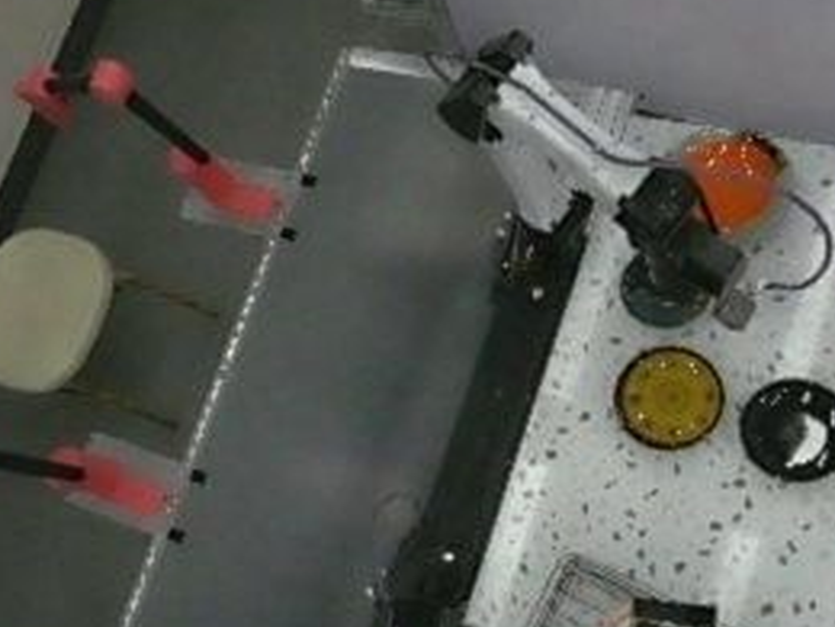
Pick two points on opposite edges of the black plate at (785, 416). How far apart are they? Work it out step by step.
True size ≈ 14.9 cm
Endpoints: (796, 377), (796, 481)
Size in pixels = 481 - 377 = 104 px
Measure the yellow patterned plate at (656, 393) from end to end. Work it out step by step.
True size ≈ 14.9 cm
Endpoints: (620, 397), (725, 397)
Size in pixels = 725 - 620 = 105 px
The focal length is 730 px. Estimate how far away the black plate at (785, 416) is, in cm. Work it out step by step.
Depth = focal length × true size / size in pixels = 730 × 14.9 / 104 = 104.6 cm
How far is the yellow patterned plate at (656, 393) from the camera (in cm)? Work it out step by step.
Depth = focal length × true size / size in pixels = 730 × 14.9 / 105 = 103.6 cm
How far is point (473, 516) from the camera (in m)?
1.133
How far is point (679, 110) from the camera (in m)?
1.223
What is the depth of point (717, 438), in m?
1.074
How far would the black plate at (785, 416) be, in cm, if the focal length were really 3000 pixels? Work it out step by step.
Depth = focal length × true size / size in pixels = 3000 × 14.9 / 104 = 429.8 cm
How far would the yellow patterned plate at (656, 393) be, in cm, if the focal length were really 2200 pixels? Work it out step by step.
Depth = focal length × true size / size in pixels = 2200 × 14.9 / 105 = 312.2 cm
